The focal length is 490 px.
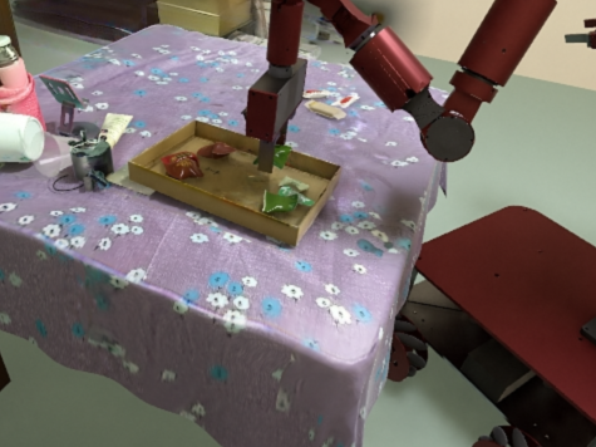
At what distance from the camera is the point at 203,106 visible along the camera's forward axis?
107.0 cm

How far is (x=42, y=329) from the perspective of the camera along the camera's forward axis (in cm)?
76.2

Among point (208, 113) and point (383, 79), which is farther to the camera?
point (208, 113)

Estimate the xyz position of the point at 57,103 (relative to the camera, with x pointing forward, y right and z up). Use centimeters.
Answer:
(98.9, -50.7, 25.2)

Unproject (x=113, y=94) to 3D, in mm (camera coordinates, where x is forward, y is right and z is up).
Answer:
(1051, -409, 285)

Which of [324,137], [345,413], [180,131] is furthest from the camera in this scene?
[324,137]

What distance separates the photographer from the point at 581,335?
120.2cm

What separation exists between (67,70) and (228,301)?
2.564ft

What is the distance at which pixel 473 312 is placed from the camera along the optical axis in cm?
121.5

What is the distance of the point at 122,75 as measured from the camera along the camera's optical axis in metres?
1.123

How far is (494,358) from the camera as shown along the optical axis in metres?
1.266

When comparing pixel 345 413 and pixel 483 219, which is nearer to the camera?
pixel 345 413

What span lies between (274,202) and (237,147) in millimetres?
206

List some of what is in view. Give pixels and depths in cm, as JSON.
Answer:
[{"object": "phone stand", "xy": [67, 104], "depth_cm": 87.6}, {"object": "white cylinder", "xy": [16, 137], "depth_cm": 76.2}, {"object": "green packet", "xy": [291, 202], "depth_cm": 78.4}, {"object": "cream coloured squeeze tube", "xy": [118, 123], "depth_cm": 92.7}, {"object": "clear plastic cup", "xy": [53, 147], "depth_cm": 82.2}, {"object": "motor", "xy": [84, 152], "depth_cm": 77.3}]

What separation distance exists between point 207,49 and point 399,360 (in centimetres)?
97.4

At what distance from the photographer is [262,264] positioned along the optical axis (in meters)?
0.697

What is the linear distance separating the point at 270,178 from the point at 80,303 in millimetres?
369

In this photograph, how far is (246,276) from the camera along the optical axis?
2.185 ft
